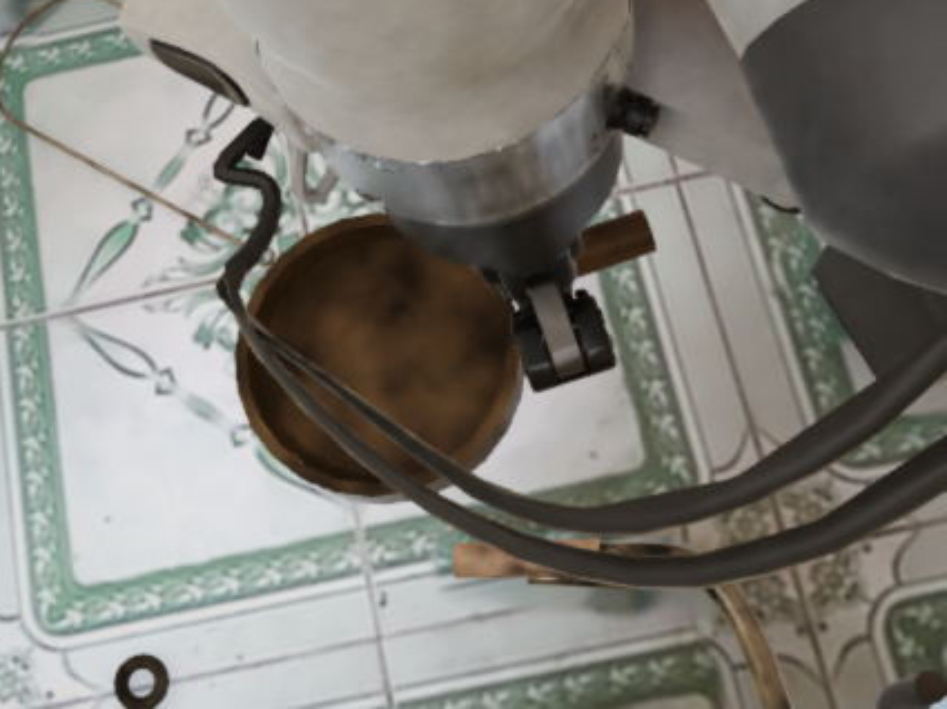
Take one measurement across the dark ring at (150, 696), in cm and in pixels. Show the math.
True span: about 4.0 cm
Edges: (113, 681), (169, 681)
Apparent span = 169 - 113 = 56 px
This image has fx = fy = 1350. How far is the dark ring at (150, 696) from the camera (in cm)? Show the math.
Distance from the camera = focal length * true span / apparent span = 1350 * 4.0 / 56 = 96.4 cm
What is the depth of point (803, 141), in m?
0.218
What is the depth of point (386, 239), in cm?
54.1
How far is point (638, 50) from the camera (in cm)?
33.1
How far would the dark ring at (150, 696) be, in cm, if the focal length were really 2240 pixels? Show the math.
Distance from the camera = focal length * true span / apparent span = 2240 * 4.0 / 56 = 160.0 cm
